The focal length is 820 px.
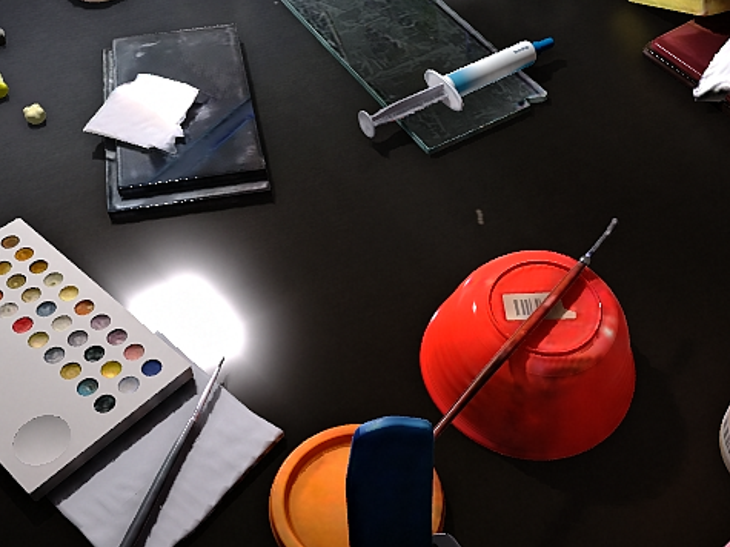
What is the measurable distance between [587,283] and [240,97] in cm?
26.5

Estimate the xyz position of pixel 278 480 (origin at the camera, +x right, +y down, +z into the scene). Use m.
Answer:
(-0.040, 0.096, 0.376)

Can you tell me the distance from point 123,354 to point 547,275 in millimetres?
217

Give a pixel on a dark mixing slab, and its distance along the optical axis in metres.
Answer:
(215, 120), 0.524 metres

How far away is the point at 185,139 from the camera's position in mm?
514

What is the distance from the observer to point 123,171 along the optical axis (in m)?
0.50

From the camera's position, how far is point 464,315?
0.39 m

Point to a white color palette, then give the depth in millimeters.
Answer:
[5, 375], 411 millimeters

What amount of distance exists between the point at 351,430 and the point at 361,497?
0.994 feet

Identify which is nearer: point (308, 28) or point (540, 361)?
point (540, 361)

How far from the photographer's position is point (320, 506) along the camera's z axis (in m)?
0.37

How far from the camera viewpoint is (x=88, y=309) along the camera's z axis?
17.26 inches

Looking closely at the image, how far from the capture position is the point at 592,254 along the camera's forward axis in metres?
0.40

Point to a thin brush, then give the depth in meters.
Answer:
[501,352], 0.365 meters

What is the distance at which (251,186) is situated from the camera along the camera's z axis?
0.50 metres

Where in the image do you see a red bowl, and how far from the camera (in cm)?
(550,367), 36.9 cm

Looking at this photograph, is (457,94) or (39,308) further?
(457,94)

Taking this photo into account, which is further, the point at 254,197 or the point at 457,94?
the point at 457,94

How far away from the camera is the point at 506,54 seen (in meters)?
0.56

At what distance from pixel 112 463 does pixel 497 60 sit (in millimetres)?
351

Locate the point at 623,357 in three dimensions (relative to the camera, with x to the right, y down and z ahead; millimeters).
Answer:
(124, 40, 386)
